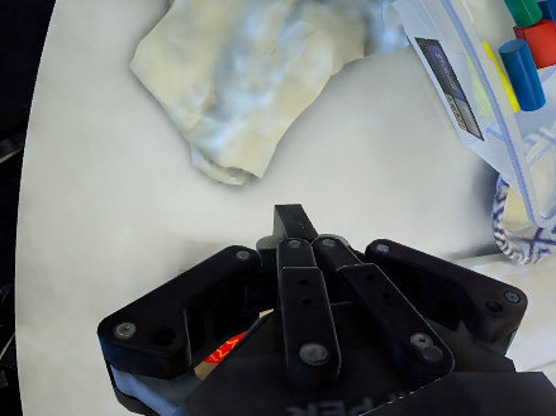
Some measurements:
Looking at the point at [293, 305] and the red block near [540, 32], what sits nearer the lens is the point at [293, 305].
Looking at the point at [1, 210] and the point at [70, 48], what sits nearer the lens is the point at [70, 48].
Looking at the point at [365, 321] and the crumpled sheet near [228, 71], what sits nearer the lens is the point at [365, 321].
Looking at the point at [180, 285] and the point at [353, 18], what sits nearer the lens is the point at [180, 285].
